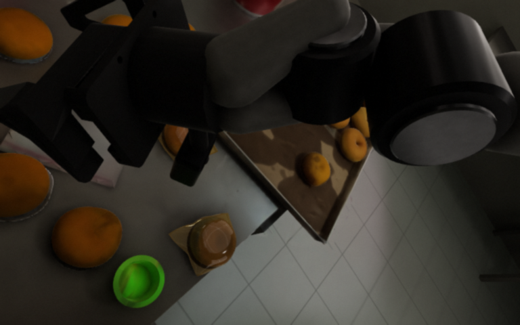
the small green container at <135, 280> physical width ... 7.0 centimetres
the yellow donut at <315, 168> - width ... 7.8 centimetres
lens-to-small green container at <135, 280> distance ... 48.4 centimetres
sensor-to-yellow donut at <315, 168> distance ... 72.2 centimetres
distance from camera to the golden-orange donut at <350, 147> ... 82.0 centimetres
